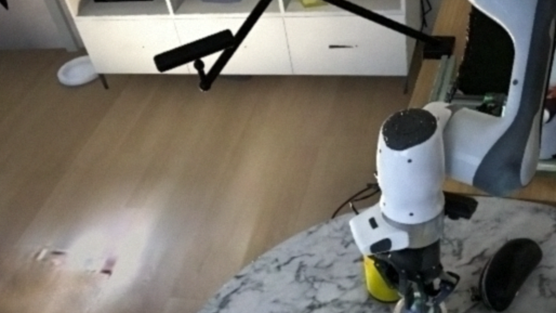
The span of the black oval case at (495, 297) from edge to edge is 70 mm.
